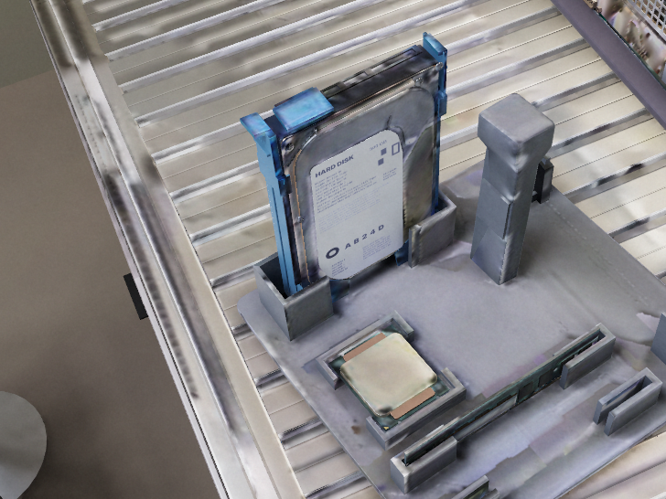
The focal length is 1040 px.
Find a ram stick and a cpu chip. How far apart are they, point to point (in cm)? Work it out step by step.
Ram stick: pixel (504, 398), depth: about 56.3 cm
Cpu chip: pixel (392, 366), depth: about 59.3 cm
Gap across the image: about 5.9 cm
Depth gap = 59.3 - 56.3 = 3.0 cm
Straight-line distance = sqrt(gap across the image^2 + depth gap^2) = sqrt(5.9^2 + 3.0^2) = 6.6 cm
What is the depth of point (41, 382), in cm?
140.3
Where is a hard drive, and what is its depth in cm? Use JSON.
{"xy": [373, 189], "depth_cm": 58.2}
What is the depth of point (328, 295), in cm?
61.8
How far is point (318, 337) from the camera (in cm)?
62.6
